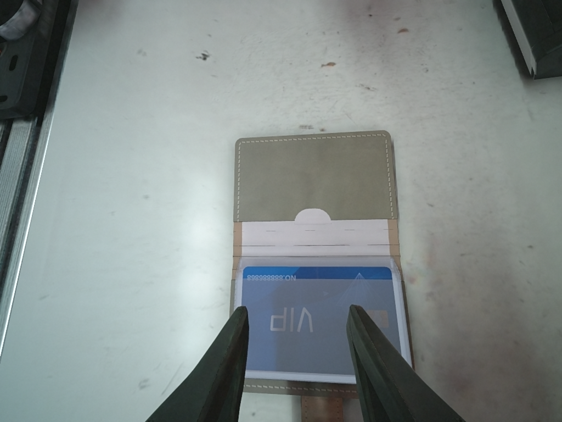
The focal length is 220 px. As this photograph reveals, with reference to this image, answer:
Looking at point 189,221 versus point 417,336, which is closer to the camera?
point 417,336

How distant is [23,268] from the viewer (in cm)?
15.5

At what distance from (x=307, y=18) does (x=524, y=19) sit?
14.1 cm

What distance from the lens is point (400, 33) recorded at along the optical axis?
0.552 feet

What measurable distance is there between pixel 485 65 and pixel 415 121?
6.8cm

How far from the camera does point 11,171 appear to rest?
0.591 ft

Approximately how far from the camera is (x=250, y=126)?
0.16 metres

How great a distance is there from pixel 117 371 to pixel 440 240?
0.708 ft

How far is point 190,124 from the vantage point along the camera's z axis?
0.17m

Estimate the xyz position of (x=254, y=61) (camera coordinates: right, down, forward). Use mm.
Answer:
(-22, -122, 176)

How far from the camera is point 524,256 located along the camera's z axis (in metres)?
0.13

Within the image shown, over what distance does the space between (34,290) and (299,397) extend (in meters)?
0.19

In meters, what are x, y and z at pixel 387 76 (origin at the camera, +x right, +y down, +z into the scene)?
(0.079, -0.100, 0.161)

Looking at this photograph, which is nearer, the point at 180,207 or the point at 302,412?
the point at 302,412

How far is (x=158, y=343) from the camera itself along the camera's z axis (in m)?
0.14

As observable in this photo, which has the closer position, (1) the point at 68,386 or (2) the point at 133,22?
(1) the point at 68,386

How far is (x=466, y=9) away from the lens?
167mm
